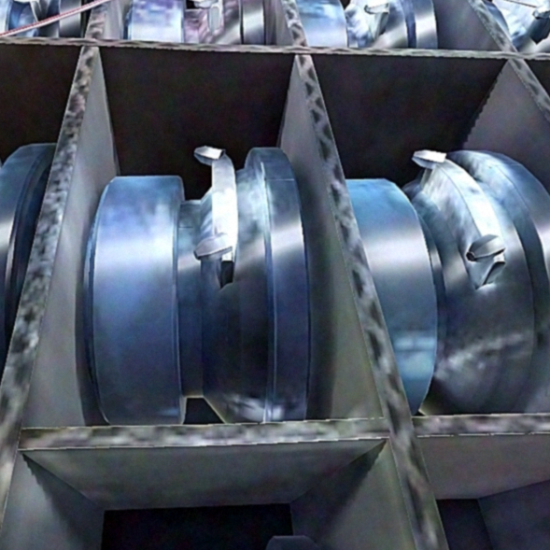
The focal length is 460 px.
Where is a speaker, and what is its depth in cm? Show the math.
Pixel: (196, 316)
Edge pixels: (83, 289), (308, 282)
Size in the image = √((308 - 83)² + (289 - 282)²) = 225 px
Actual size ≈ 3.4 cm
Depth = focal length · actual size / size in the image = 460 · 3.4 / 225 = 7.0 cm
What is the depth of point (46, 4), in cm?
11.0
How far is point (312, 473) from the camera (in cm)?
6.9
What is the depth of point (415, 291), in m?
0.072
